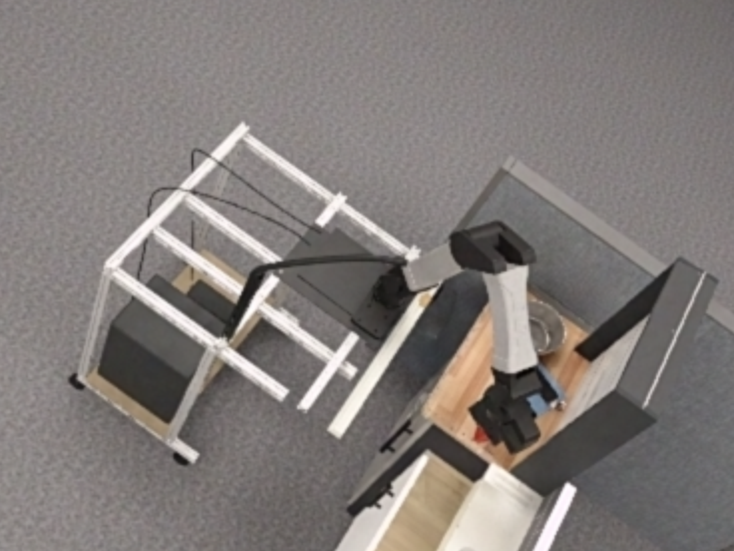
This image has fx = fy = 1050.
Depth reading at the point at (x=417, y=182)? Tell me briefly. The depth is 3.11 metres.
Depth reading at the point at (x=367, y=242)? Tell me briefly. The depth is 2.95 metres.
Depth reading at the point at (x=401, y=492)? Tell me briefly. The depth is 2.09 metres.
